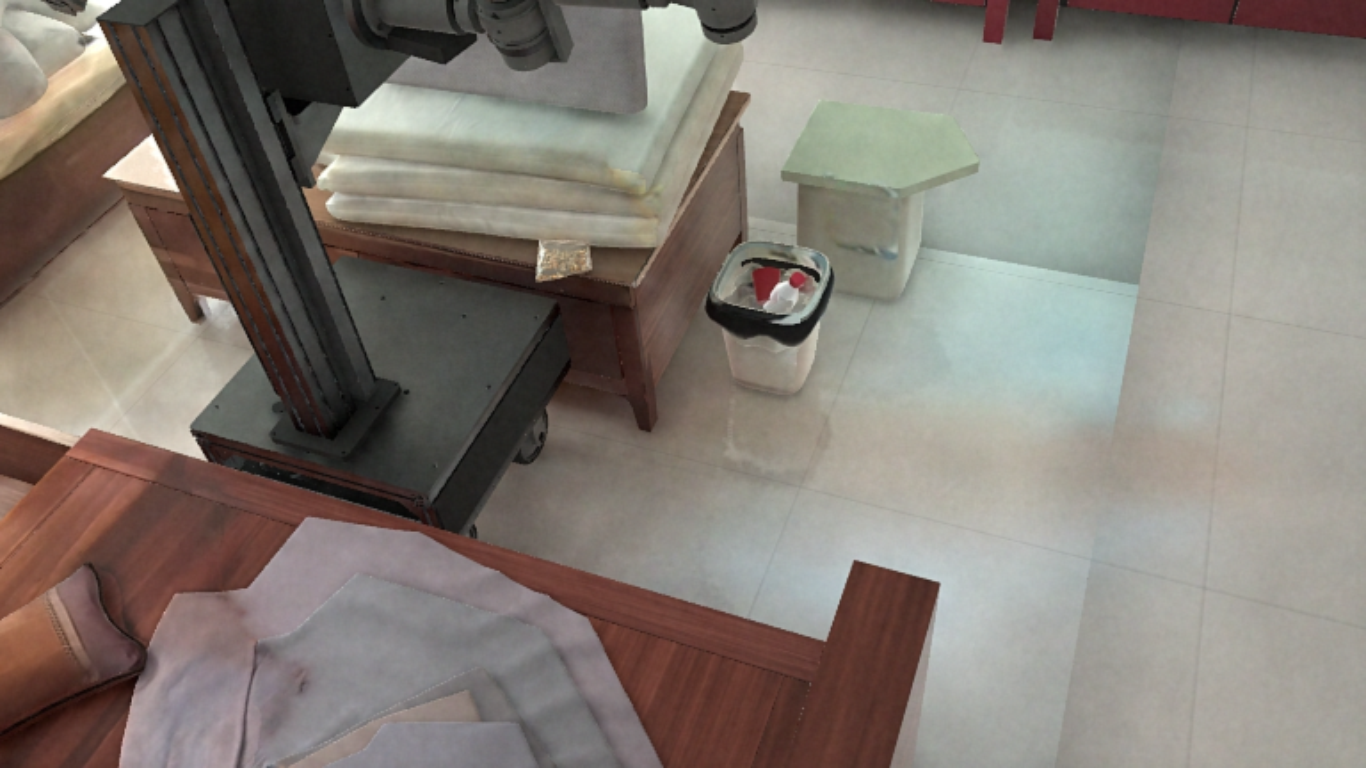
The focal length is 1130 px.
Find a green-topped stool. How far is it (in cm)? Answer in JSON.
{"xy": [879, 184], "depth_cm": 252.8}
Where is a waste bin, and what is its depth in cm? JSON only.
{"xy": [774, 354], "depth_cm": 246.8}
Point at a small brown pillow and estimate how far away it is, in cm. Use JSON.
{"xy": [45, 664], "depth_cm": 175.0}
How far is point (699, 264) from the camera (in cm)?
258.9
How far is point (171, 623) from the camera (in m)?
1.843
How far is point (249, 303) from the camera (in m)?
1.792
